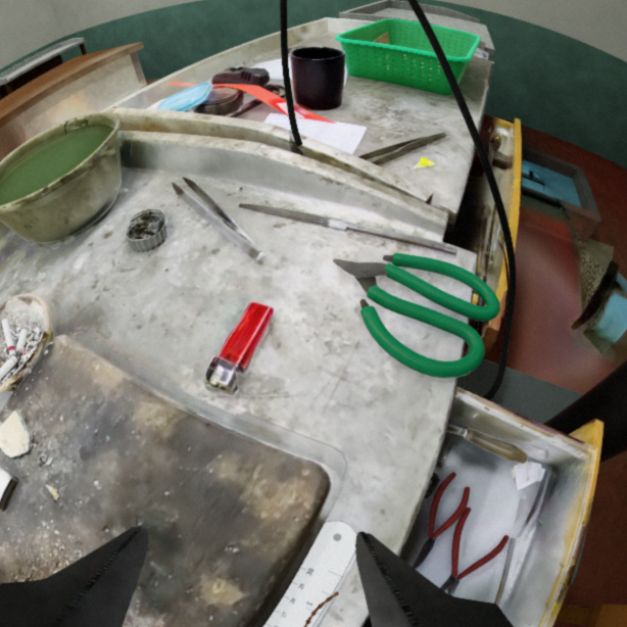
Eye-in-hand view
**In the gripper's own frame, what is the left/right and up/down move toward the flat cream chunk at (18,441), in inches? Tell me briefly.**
You'd move 6.3 inches left and 1.6 inches down.

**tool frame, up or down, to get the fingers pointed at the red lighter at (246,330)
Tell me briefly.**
It's up in the gripper's frame.

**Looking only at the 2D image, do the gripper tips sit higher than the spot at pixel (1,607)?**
Yes.

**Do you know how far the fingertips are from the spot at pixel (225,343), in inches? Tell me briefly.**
I'd put it at 7.3 inches.

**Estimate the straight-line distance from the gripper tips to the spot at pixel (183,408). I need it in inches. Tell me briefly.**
Something like 5.5 inches.

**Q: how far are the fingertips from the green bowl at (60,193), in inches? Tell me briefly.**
Approximately 13.7 inches.

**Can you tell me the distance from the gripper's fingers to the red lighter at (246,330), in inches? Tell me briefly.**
My estimate: 7.5 inches.

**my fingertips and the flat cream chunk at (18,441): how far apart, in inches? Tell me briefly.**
I estimate 7.9 inches.

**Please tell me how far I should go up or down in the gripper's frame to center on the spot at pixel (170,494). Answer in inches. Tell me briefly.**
The gripper should go 2.0 inches down.

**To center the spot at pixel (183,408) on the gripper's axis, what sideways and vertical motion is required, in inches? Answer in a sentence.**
It's 1.8 inches left and 0.5 inches down in the gripper's frame.

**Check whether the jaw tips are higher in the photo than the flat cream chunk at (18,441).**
No.

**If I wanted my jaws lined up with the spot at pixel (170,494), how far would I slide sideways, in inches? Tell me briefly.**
Just about 1.9 inches left.

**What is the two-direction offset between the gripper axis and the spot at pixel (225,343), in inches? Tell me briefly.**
Move 1.1 inches left and 0.8 inches up.

